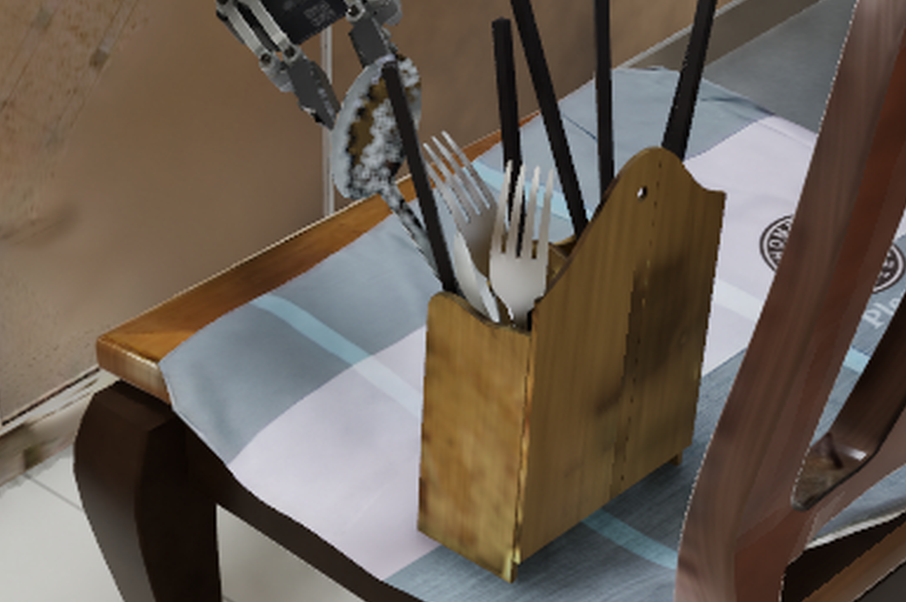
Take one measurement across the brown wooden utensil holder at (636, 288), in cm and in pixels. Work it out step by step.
Actual size ≈ 17.7 cm
Edge pixels: (419, 476), (717, 266)
Size in pixels = √((717 - 419)² + (476 - 266)²) = 365 px
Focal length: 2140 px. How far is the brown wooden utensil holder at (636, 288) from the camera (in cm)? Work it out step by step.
Depth = focal length × actual size / size in pixels = 2140 × 17.7 / 365 = 103.8 cm
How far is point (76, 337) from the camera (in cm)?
180.4
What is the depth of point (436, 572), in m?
1.042
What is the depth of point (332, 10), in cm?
107.1
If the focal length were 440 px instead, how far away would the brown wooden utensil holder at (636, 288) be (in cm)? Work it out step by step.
Depth = focal length × actual size / size in pixels = 440 × 17.7 / 365 = 21.3 cm
